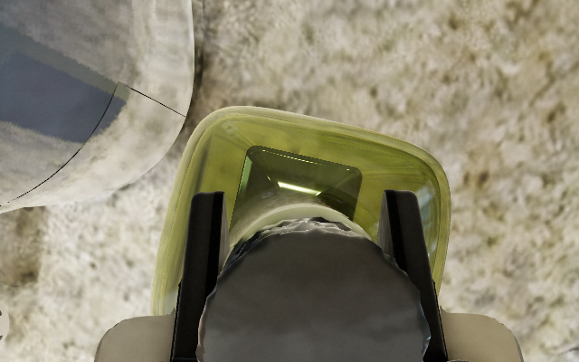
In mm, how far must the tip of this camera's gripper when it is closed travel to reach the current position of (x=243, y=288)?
52

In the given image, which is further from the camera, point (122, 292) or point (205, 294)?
point (122, 292)

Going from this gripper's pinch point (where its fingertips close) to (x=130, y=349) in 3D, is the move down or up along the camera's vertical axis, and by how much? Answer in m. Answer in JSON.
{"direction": "down", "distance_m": 0.019}

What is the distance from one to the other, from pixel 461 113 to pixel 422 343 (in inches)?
12.72

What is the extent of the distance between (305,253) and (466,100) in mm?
328

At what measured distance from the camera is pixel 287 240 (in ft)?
0.275

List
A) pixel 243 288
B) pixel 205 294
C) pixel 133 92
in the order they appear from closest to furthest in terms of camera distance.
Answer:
pixel 243 288, pixel 205 294, pixel 133 92

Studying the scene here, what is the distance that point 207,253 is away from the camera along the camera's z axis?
11.4 cm

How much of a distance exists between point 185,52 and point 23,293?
180 millimetres

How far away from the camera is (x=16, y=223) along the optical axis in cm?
39.0

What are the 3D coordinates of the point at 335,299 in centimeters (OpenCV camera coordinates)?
(0.6, 1.5, 8.4)

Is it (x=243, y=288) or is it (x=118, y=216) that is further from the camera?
(x=118, y=216)

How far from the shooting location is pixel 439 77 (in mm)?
389

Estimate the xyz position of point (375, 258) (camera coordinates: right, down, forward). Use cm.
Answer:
(1.1, 1.0, 8.4)

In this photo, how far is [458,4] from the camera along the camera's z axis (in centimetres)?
38.8

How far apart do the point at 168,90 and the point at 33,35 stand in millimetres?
151

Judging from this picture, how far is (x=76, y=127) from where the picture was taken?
207 millimetres

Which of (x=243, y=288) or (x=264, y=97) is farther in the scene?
(x=264, y=97)

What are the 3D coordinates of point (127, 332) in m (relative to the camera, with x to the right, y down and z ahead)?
(-0.027, 0.025, 0.106)

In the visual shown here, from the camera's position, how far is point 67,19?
0.175 metres

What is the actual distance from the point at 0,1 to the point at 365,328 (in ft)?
0.367

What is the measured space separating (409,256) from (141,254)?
0.981ft

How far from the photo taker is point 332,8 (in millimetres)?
388

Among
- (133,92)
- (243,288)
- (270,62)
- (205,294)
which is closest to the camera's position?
(243,288)

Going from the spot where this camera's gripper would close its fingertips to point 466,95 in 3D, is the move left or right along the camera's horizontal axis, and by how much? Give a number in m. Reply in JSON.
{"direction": "right", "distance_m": 0.103}

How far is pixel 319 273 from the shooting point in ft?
0.275

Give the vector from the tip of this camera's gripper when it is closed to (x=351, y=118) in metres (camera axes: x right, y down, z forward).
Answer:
(0.034, -0.046, 0.254)
